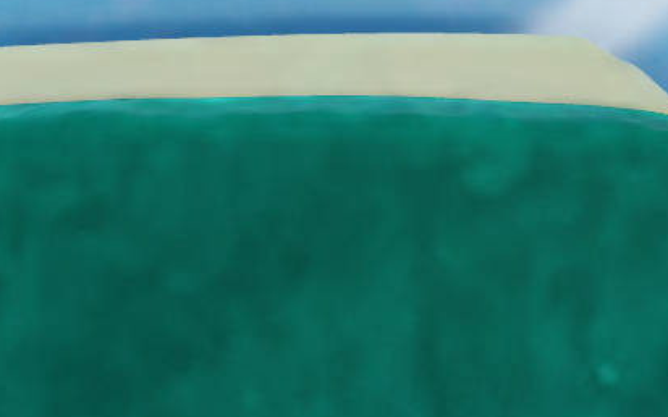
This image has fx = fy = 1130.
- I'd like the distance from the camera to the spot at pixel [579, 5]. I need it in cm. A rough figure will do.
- 12 cm.
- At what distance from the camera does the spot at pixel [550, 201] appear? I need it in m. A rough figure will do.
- 0.08 m.
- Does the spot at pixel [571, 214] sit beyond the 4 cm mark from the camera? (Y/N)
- Y.
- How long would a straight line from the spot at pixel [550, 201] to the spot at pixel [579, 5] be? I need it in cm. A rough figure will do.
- 4 cm.
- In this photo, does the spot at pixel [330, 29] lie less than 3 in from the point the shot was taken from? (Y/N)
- N.
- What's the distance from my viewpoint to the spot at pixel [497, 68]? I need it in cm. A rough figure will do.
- 10 cm.
